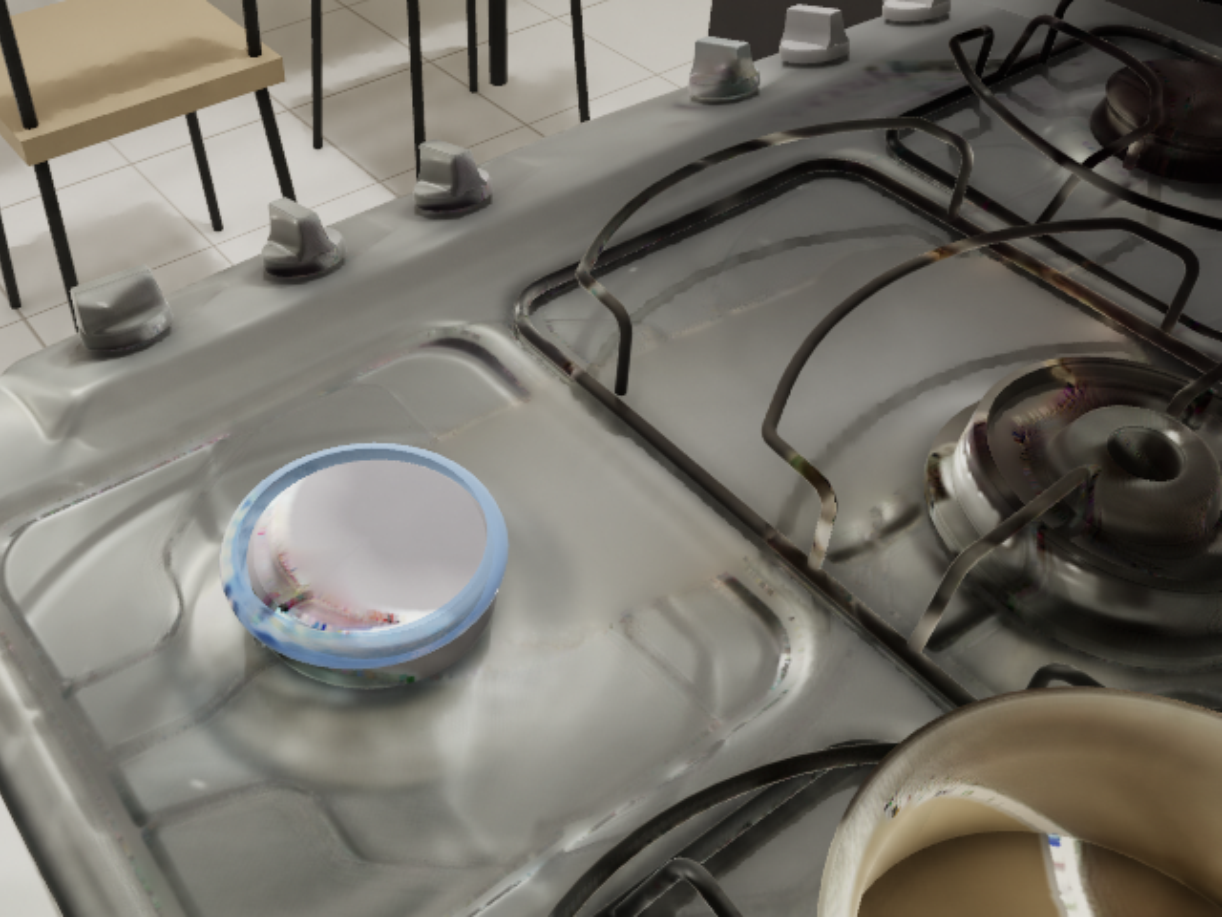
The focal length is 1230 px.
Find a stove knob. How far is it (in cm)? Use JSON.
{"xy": [711, 60], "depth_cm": 67.2}
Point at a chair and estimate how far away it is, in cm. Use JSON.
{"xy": [46, 54], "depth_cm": 170.2}
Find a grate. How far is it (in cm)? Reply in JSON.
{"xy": [678, 864], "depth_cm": 32.1}
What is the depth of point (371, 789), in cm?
38.8
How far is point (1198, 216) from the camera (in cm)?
53.4
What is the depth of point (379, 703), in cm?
39.8
